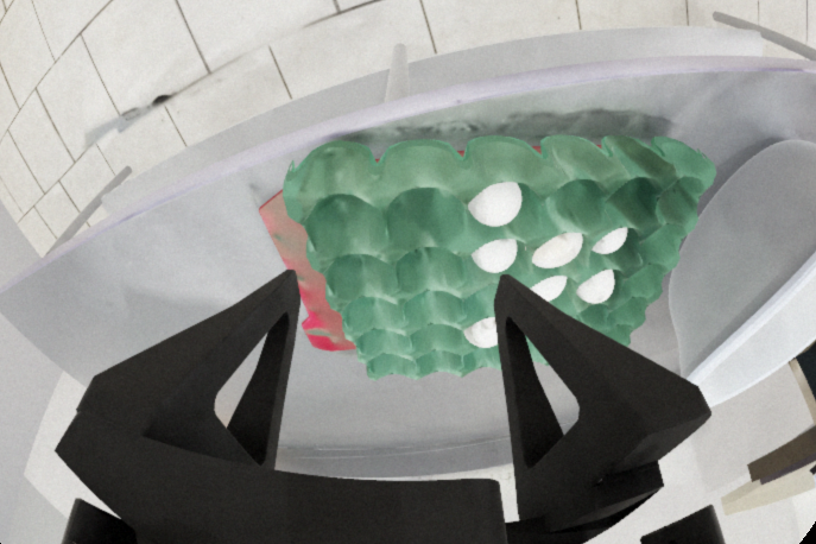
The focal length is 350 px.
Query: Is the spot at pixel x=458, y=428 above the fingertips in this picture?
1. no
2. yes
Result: 1
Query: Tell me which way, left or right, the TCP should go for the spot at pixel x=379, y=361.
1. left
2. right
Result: 1
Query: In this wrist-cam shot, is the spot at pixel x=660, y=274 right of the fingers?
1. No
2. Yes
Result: 2
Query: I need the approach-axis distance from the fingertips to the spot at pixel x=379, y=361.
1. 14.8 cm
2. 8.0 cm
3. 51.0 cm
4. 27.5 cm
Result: 1
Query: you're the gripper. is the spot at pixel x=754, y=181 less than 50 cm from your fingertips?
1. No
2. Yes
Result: 2
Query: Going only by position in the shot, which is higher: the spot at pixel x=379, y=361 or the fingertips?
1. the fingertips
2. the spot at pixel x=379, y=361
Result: 1
